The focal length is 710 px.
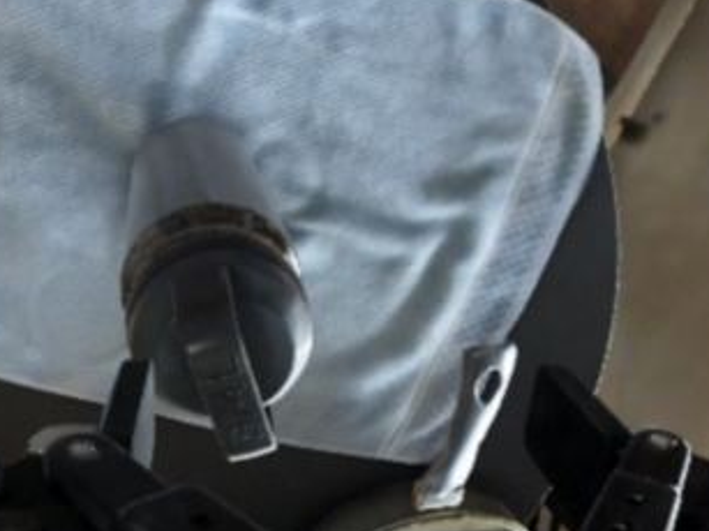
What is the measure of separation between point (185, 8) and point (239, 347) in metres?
0.298

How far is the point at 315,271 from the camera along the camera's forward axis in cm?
55.4

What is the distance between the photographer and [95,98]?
0.444 metres

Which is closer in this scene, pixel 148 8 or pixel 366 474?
pixel 148 8

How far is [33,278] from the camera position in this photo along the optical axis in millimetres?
495

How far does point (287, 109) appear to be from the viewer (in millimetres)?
495

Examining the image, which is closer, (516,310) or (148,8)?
(148,8)

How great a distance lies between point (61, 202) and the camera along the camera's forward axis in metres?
0.478

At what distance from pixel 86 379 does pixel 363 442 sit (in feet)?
0.829

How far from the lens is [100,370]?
541mm

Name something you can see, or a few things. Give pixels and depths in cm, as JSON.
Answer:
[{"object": "black lid", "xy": [241, 301], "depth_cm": 26.3}, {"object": "frying pan", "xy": [437, 481], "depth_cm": 59.3}]

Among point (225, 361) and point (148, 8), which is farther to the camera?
point (148, 8)

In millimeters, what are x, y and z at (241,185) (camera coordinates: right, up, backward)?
(-56, 40, -350)

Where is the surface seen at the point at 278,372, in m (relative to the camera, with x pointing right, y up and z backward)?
(-0.030, -0.043, -0.281)

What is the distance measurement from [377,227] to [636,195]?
35.16 inches

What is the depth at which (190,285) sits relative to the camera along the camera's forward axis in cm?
25.5

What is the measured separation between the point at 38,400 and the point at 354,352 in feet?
0.876

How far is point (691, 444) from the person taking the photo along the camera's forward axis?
37.35 inches
